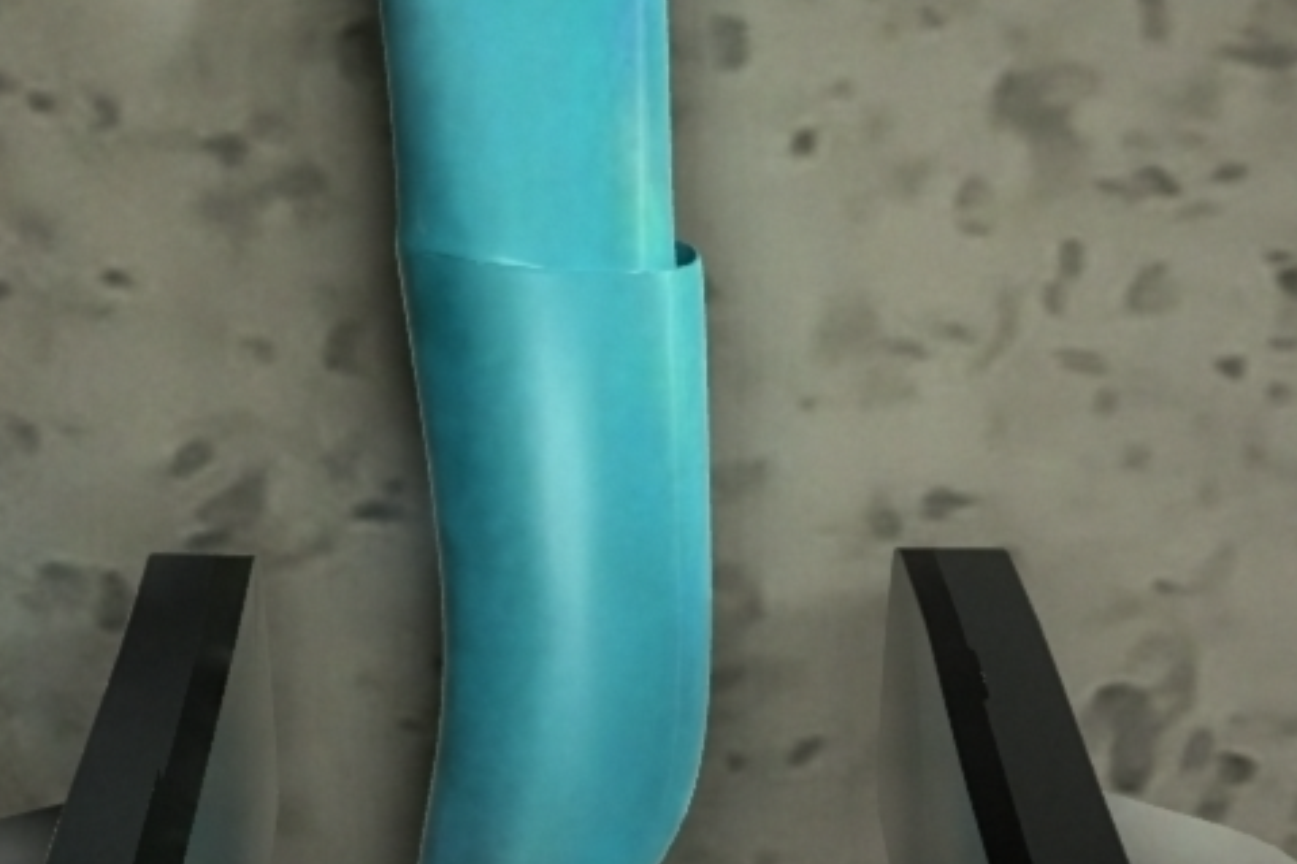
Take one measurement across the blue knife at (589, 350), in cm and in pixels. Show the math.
Real span ≈ 2.1 cm
Edges: (414, 364), (706, 341)
Span in the image = √((706 - 414)² + (364 - 341)²) = 293 px
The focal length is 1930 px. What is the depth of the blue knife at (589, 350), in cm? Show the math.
Distance = focal length · real span / span in the image = 1930 · 2.1 / 293 = 13.8 cm
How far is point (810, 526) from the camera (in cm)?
15.2
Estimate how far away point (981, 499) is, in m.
0.151
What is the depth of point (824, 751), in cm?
15.7
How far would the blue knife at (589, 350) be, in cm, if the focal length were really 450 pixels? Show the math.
Distance = focal length · real span / span in the image = 450 · 2.1 / 293 = 3.2 cm
